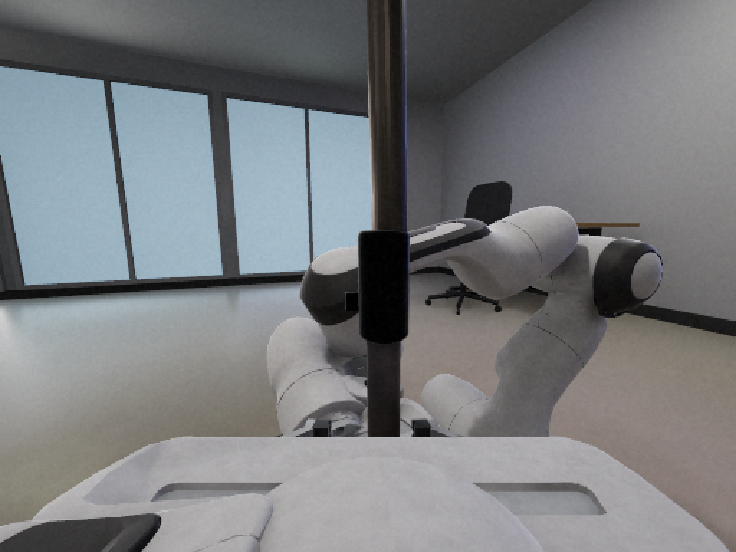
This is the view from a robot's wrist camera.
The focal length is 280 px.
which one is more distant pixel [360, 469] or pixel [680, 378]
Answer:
Pixel [680, 378].
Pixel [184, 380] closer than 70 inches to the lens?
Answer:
Yes.
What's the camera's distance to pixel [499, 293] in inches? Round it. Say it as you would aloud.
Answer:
Sixteen inches.
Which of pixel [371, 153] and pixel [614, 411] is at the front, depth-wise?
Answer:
Pixel [371, 153].
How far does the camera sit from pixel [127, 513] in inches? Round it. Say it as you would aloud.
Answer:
Three inches.
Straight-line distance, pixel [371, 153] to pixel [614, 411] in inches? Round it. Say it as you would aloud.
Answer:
Fifty-six inches.
